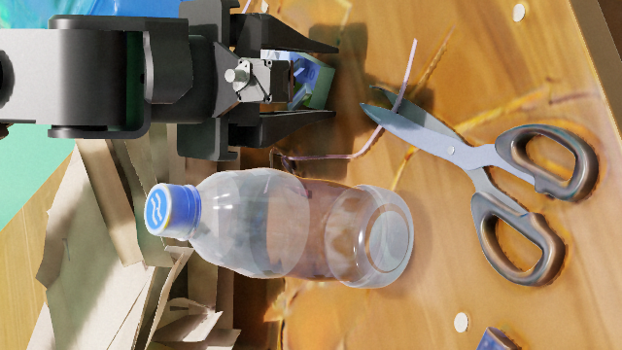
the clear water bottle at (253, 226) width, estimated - 6 cm.
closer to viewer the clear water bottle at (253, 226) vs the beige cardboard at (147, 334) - The clear water bottle.
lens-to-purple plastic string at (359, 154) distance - 92 cm.
